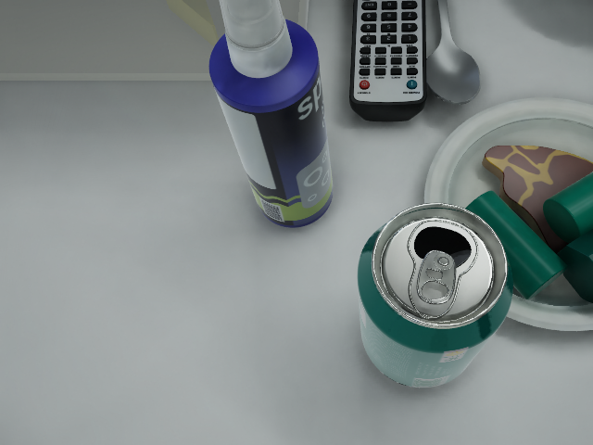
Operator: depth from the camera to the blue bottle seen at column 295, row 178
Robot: 13.3 inches.
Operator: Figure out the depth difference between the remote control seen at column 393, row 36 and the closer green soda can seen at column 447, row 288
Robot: 6.9 inches.
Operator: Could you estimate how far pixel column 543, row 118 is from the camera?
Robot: 15.7 inches.
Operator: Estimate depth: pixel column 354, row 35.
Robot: 17.0 inches.
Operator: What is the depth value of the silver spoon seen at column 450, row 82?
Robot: 16.8 inches.
